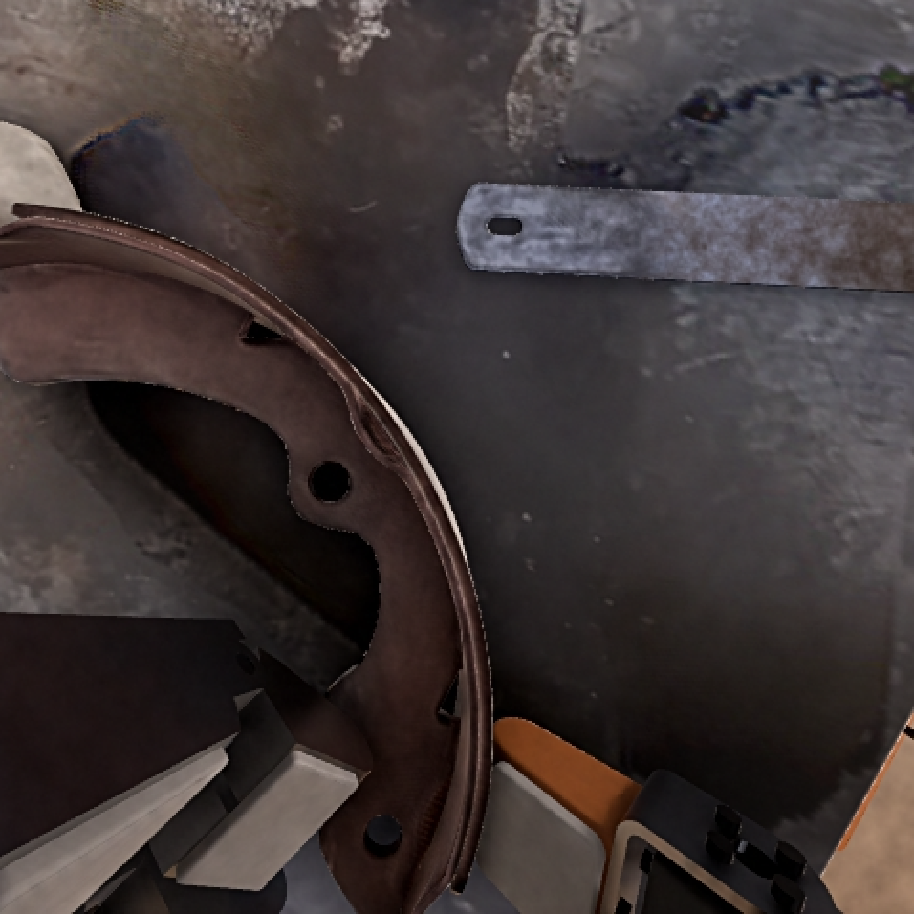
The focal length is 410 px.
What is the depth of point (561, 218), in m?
0.125
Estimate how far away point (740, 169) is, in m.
0.126
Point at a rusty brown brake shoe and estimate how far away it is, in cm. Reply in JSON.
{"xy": [79, 326], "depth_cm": 10.7}
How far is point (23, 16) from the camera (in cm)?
13.2
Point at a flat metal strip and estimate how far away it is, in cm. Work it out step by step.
Position in the image: (825, 234)
Opposite edges: (751, 284), (755, 195)
Span in pixels = √((755 - 751)² + (284 - 195)²) = 89 px
True span ≈ 2.7 cm
Distance = focal length × true span / span in pixels = 410 × 2.7 / 89 = 12.4 cm
